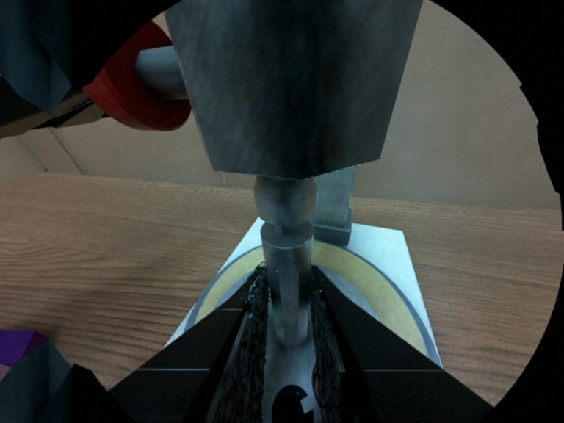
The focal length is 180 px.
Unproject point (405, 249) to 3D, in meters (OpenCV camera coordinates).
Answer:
(0.143, 0.044, 0.208)

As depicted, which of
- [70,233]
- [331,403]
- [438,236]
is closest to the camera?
[331,403]

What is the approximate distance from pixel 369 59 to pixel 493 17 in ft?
0.051

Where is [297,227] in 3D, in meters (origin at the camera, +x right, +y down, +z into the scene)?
(0.005, 0.006, 0.064)

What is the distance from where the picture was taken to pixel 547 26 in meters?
0.010

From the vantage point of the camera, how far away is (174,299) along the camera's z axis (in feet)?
0.716

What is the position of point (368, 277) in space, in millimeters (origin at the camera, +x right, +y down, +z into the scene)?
(80, 61, 165)

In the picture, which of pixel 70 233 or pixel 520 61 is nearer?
pixel 520 61

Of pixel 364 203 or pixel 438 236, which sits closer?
pixel 438 236

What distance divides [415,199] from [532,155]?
0.165 metres

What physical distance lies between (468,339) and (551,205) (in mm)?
365

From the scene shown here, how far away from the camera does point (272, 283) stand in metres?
0.076

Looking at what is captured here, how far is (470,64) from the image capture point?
9.63 inches

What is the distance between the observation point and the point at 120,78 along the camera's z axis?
0.040 meters

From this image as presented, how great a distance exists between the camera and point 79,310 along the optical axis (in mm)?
213

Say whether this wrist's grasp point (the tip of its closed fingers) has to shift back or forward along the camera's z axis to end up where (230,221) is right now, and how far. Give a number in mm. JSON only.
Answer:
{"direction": "forward", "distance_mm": 242}

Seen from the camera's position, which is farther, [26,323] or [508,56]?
[26,323]

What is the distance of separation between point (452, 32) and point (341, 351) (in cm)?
38.7

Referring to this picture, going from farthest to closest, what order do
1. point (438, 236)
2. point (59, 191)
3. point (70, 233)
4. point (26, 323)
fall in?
point (59, 191), point (70, 233), point (438, 236), point (26, 323)

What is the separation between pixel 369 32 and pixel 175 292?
27.9 centimetres

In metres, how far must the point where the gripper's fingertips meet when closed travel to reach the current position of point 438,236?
0.307

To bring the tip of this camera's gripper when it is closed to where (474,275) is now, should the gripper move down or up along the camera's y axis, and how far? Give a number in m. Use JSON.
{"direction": "down", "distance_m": 0.046}

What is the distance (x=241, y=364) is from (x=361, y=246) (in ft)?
0.660

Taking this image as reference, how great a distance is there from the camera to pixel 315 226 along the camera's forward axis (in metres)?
0.212

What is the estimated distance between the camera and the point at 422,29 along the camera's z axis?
9.31 inches

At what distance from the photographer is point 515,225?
29.4cm

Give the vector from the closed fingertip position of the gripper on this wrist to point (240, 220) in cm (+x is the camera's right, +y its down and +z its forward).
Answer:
(-8.3, -1.7, 24.2)
